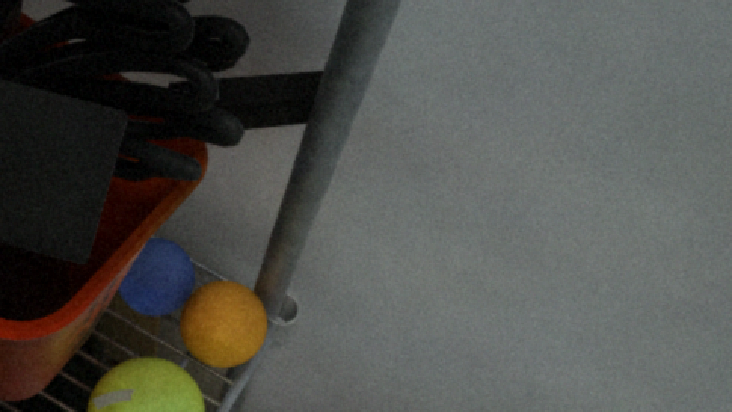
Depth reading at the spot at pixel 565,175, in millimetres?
534 mm
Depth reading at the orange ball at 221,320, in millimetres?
587 mm
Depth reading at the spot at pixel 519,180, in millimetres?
553 mm
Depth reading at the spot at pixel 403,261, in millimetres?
670 mm
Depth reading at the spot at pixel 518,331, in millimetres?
677 mm
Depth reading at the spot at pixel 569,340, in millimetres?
659 mm
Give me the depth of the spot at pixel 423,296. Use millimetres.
695 mm
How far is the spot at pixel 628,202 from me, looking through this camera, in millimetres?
531 mm
